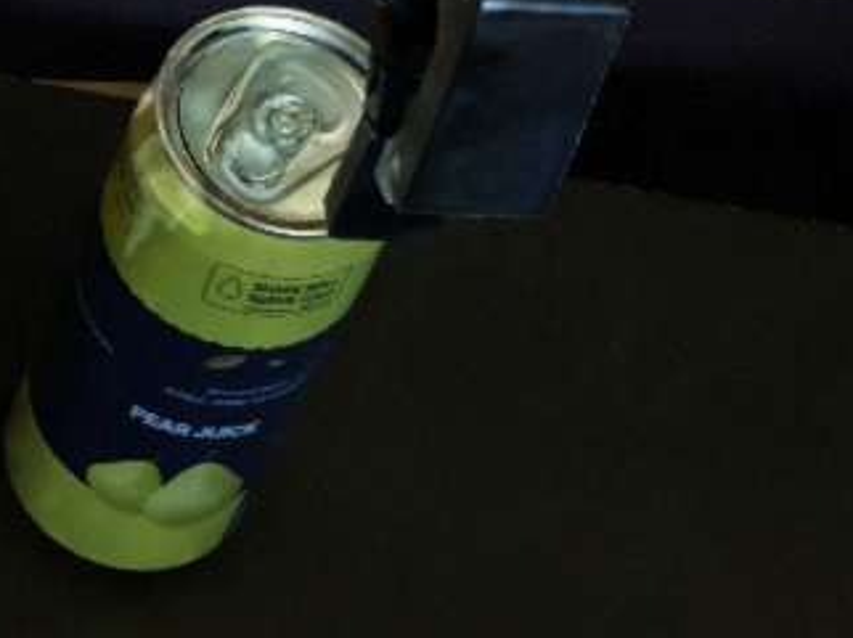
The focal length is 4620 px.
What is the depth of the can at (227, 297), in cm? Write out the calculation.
Actual size ≈ 5.6 cm
Edges: (82, 236), (333, 342)
Size in pixels = √((333 − 82)² + (342 − 236)²) = 272 px
Depth = focal length × actual size / size in pixels = 4620 × 5.6 / 272 = 95.1 cm
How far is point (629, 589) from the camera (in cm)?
105.1
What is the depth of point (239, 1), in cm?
112.9
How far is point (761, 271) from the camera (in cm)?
110.8
